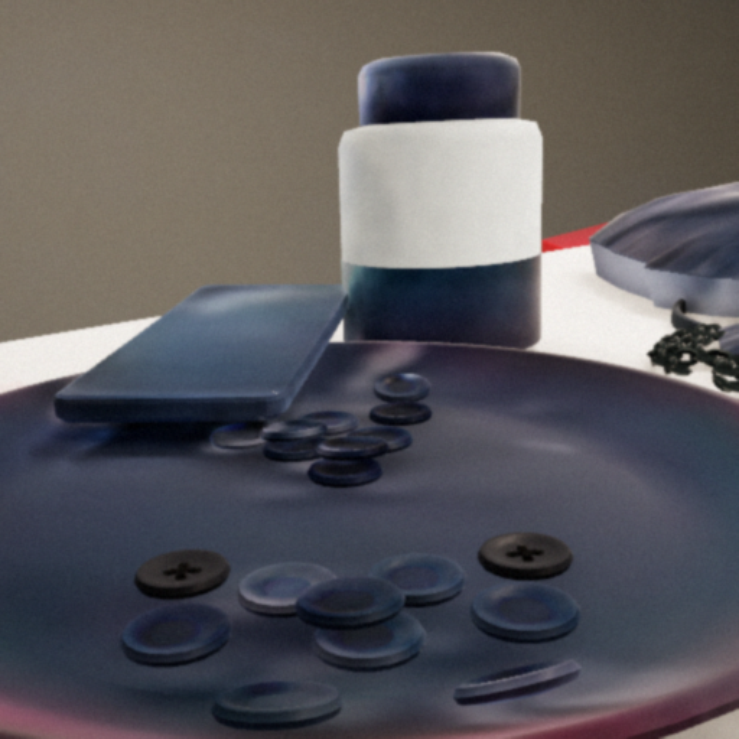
1. Between the button at pixel (x=533, y=606) and the point at (x=52, y=666), what's the distance? No need to be exact.
The distance is about 9cm.
2. In terms of distance to the camera, which is greater: the button at pixel (x=533, y=606) or the point at (x=531, y=400)?
The point at (x=531, y=400) is the more distant one.
3. Estimate the camera's range to the blue phone at pixel (x=199, y=365). No need to be exact.
Approximately 31cm.
4. Compute the depth of the cylindrical container at pixel (x=443, y=97) in camera coordinates. No need to be exact.
36cm from the camera.
